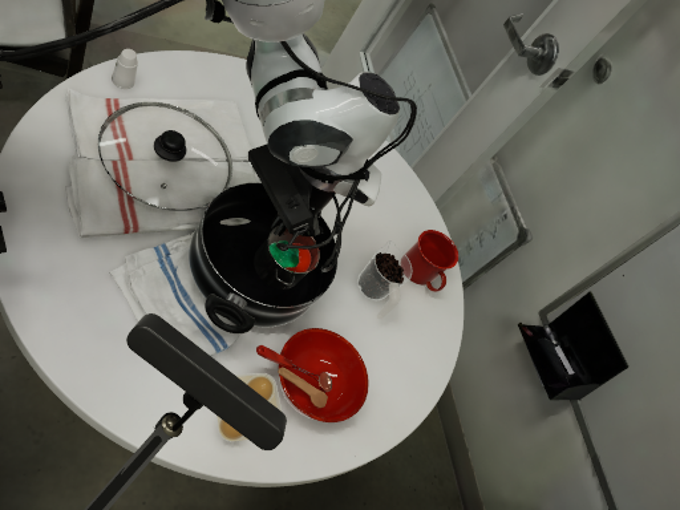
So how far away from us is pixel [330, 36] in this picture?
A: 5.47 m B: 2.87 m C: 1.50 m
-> B
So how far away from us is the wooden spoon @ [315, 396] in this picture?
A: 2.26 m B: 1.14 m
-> B
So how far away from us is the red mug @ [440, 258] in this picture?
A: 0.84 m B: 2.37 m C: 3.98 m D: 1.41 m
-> D
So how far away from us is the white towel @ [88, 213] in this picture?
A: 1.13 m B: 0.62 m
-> A
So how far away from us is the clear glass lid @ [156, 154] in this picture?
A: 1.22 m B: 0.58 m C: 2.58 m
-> A
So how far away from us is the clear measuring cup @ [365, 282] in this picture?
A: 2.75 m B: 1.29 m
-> B
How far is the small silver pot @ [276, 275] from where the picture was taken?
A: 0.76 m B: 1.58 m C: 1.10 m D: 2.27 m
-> C
